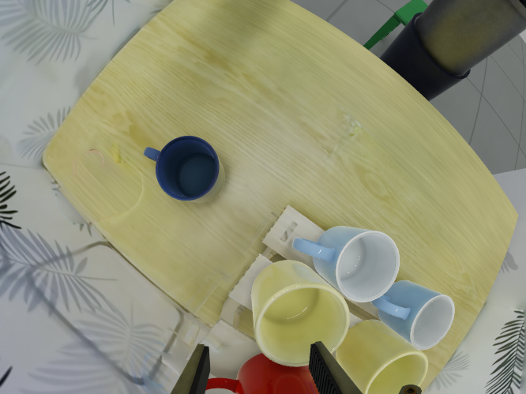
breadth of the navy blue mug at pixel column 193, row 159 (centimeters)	8
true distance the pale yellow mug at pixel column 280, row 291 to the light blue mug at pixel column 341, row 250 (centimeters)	9
